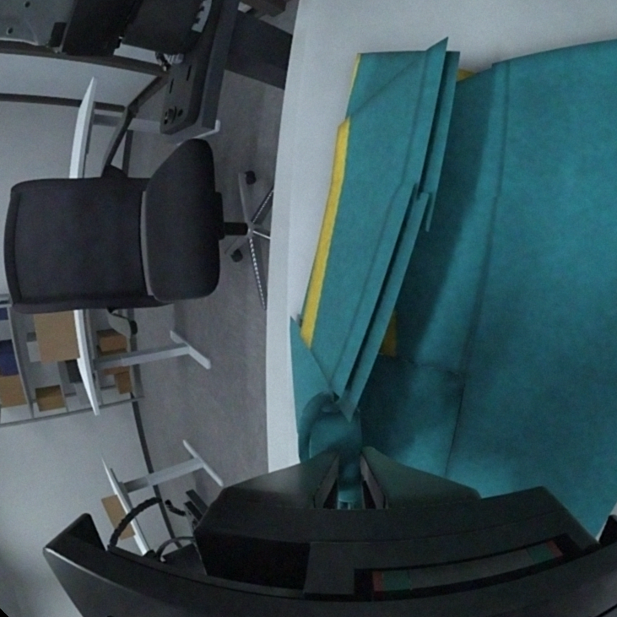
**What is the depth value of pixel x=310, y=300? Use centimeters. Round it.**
15 centimeters.

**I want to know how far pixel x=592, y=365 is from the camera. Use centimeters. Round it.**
8 centimeters.

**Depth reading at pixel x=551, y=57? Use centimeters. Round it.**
7 centimeters.

